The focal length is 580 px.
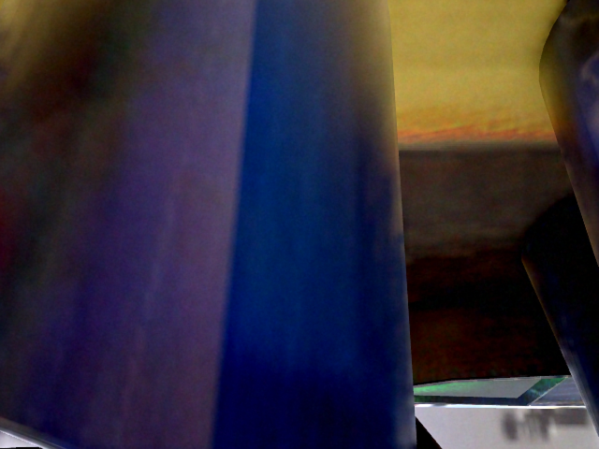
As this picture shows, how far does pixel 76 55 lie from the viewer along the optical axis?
0.273 ft

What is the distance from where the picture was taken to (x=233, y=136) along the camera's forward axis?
3.01 inches

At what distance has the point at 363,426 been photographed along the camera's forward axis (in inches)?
2.72

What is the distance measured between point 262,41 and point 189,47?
0.039ft

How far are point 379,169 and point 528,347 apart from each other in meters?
0.275

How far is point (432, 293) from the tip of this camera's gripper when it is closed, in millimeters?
253

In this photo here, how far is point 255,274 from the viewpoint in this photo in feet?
0.220

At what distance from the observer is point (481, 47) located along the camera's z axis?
0.194 meters

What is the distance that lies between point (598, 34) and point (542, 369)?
0.718 feet

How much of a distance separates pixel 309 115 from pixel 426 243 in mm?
229

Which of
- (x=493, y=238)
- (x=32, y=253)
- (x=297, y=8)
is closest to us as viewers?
(x=32, y=253)

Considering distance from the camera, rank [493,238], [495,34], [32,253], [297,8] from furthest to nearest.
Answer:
[493,238], [495,34], [297,8], [32,253]

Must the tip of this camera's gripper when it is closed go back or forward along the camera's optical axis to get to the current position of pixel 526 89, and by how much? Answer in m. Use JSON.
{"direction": "forward", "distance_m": 0.097}

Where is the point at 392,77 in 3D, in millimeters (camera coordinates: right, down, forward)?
(21, -33, 130)

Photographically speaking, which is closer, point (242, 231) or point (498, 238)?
point (242, 231)

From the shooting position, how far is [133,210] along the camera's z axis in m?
0.066

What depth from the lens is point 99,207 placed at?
0.217 ft

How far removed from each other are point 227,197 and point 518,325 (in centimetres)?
31.1

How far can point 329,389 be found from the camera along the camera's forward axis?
6.6cm

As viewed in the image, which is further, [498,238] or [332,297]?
[498,238]

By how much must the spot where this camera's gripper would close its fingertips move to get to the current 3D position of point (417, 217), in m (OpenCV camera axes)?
(0.050, -0.043, 0.170)

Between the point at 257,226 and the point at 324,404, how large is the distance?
0.073 feet

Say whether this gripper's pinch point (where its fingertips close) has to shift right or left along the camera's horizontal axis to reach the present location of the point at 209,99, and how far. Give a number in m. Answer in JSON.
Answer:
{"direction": "left", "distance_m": 0.020}

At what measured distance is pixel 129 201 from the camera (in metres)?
0.067

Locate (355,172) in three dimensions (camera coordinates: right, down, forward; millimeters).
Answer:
(9, -8, 89)

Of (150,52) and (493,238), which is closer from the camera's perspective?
(150,52)

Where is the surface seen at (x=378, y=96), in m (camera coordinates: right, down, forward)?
(0.015, -0.024, 0.108)
